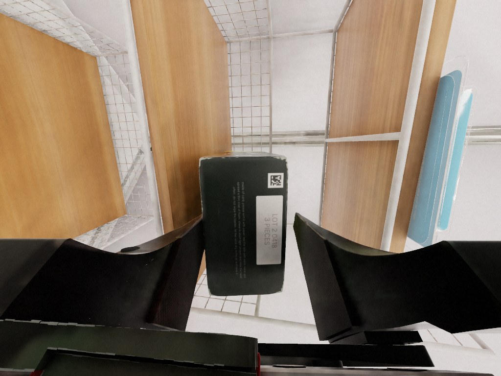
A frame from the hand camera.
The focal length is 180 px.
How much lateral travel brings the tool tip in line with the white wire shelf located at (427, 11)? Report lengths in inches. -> 3.3 to the right
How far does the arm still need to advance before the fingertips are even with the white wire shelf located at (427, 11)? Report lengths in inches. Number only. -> 1.7
